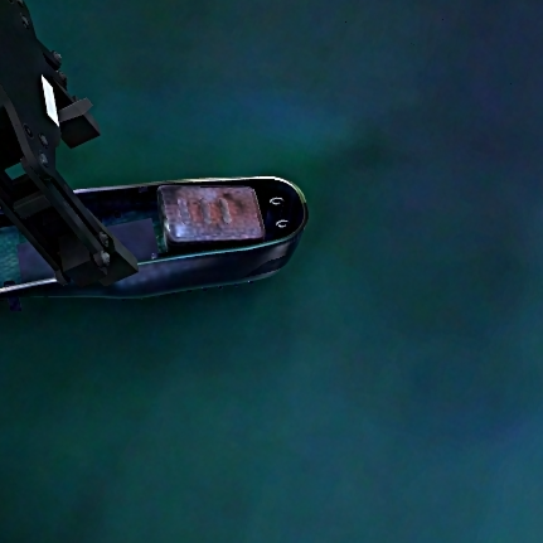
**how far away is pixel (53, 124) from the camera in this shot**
roughly 32.8 centimetres

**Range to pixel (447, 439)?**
roughly 43.6 centimetres

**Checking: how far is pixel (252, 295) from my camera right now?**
roughly 45.6 centimetres

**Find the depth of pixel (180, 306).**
roughly 44.6 centimetres

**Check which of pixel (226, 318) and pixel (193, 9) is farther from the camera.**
pixel (193, 9)

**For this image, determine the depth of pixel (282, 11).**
roughly 55.5 centimetres

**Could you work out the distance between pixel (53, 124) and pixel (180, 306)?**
roughly 14.0 centimetres

